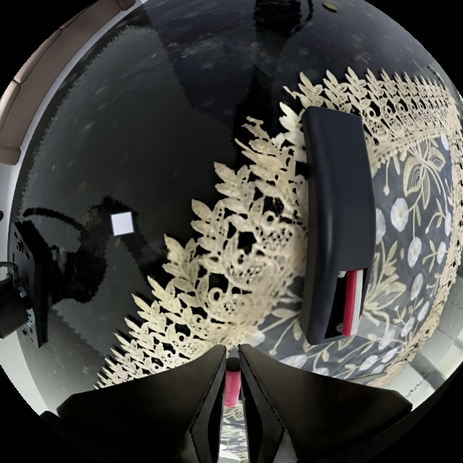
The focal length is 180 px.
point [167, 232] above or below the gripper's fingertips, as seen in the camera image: above
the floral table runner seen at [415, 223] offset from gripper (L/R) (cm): right 16.2
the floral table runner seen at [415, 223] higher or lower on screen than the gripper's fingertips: higher
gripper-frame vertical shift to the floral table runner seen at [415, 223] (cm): up 6.9
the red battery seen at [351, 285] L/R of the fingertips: right
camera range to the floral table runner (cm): 10.4
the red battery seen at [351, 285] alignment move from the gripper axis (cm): right 6.9, then up 2.9
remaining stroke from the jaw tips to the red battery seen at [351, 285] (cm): 1.0
